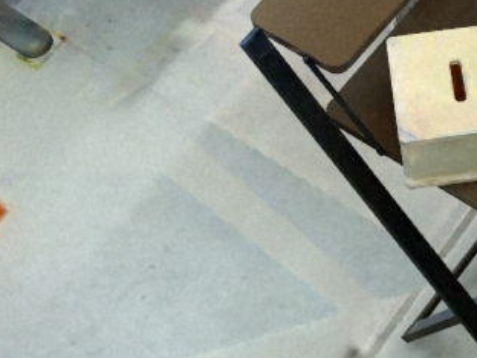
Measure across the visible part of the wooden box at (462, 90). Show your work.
Real size ≈ 18.1 cm
Edges: (454, 29), (474, 180)
Size in the image = √((474 − 454)² + (180 − 29)²) = 152 px
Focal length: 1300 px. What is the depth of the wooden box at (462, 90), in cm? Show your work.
Depth = focal length × real size ÷ size in the image = 1300 × 18.1 ÷ 152 = 154.8 cm
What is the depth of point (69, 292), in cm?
231.4
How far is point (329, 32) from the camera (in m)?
1.558
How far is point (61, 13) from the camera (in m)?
2.726
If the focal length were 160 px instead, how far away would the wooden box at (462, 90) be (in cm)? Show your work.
Depth = focal length × real size ÷ size in the image = 160 × 18.1 ÷ 152 = 19.1 cm
